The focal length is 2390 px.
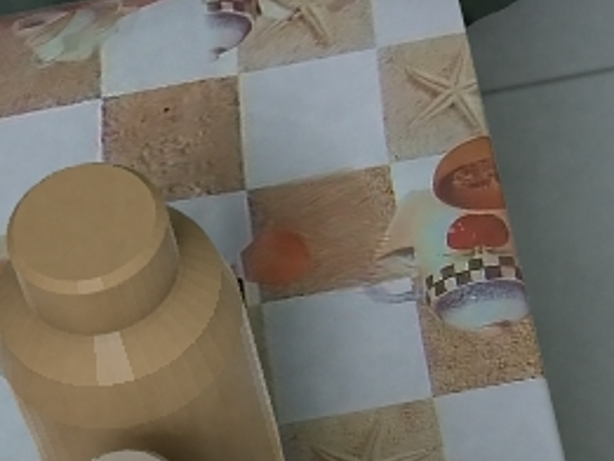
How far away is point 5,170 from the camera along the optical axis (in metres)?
1.131

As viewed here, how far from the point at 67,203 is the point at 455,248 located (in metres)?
0.283

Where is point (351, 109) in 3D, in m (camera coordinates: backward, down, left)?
(-1.125, -0.057, -0.021)

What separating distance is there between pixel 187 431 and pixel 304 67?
324 mm

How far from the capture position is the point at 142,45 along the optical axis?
116.7 centimetres

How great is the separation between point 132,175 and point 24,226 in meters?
0.042

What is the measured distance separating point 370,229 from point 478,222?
48mm

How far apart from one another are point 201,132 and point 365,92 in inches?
3.14

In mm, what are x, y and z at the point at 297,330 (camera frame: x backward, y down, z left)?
(-1055, 44, 4)

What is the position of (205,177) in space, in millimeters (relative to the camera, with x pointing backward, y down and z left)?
(-1112, -25, 47)

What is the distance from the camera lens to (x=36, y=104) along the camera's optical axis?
1.153 metres

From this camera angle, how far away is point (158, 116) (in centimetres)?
113.8

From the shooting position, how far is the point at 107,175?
83.5cm

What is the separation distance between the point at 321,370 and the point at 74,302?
245mm

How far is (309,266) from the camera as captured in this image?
3.524 feet

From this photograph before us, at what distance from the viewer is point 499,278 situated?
1.057 m

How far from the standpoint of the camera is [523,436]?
3.305 feet

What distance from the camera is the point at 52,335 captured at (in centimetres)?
83.4
